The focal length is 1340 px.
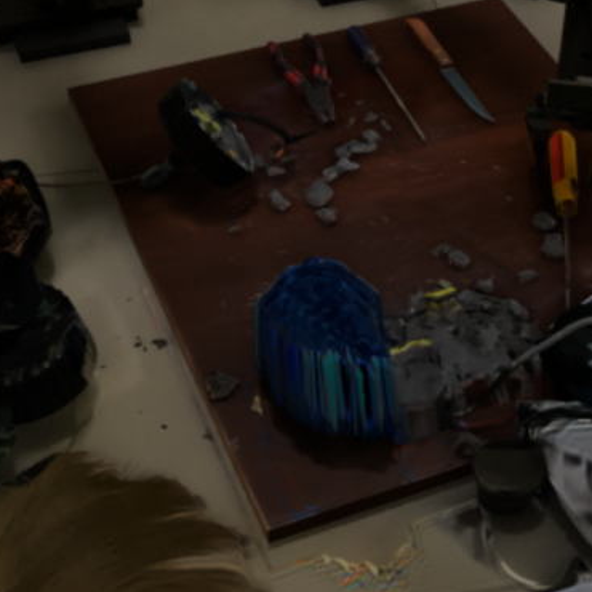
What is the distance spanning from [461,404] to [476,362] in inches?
1.92

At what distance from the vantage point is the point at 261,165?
152.3 cm

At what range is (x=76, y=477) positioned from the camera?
1.23m

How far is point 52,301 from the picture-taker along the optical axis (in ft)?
4.21

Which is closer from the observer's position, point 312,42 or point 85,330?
point 85,330

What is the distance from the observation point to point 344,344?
1.23 m

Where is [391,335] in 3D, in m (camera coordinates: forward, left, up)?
(1.327, -0.094, -0.039)

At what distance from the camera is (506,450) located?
3.975 feet

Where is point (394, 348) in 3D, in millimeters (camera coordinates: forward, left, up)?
(1312, -96, -51)

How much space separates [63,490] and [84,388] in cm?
10.6

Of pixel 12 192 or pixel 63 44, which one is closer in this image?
pixel 12 192

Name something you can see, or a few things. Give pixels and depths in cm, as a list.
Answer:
- yellow orange handled screwdriver (568, 165): 148.7 cm

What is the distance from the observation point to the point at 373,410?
1207mm

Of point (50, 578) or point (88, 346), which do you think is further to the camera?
point (88, 346)

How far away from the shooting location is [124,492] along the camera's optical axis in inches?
48.24

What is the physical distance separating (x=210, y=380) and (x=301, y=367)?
0.11 m

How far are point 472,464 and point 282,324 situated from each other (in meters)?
0.22

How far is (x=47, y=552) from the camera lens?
113.4 cm
